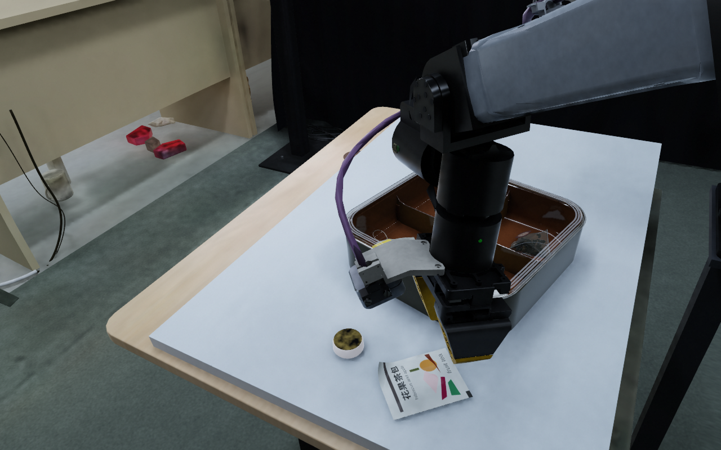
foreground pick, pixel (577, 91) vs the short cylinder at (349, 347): Pixel (577, 91).
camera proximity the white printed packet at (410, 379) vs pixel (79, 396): The white printed packet at (410, 379).
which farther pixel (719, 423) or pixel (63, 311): Pixel (63, 311).
